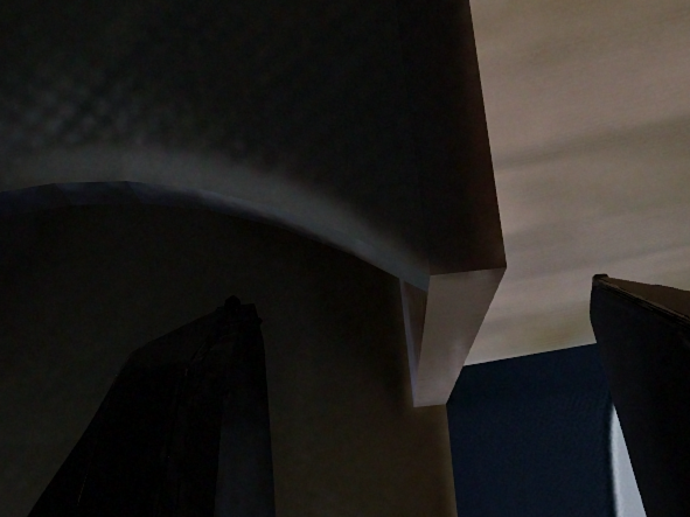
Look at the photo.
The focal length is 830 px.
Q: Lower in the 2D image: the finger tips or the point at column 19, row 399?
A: the point at column 19, row 399
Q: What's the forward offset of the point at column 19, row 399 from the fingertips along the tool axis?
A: 0.5 centimeters
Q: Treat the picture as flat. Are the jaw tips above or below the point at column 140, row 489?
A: above
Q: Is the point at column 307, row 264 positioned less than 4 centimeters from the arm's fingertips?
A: yes
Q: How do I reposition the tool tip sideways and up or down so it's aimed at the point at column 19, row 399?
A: left 5.6 centimeters, then down 1.7 centimeters
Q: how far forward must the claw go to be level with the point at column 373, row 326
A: 0.8 centimeters
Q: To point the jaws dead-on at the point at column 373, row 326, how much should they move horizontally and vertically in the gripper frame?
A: left 0.5 centimeters, then down 0.9 centimeters
